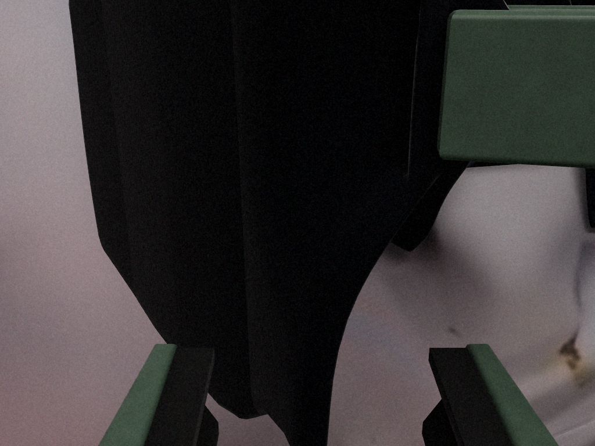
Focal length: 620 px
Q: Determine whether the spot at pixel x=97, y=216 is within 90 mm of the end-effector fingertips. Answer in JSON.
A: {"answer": false}
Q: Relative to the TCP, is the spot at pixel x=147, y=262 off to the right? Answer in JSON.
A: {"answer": false}
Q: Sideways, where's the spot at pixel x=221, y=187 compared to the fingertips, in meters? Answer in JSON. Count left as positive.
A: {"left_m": 0.025}
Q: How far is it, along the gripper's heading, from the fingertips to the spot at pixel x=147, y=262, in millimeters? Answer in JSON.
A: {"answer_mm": 112}
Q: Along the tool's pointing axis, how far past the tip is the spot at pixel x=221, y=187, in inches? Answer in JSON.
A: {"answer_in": 2.0}
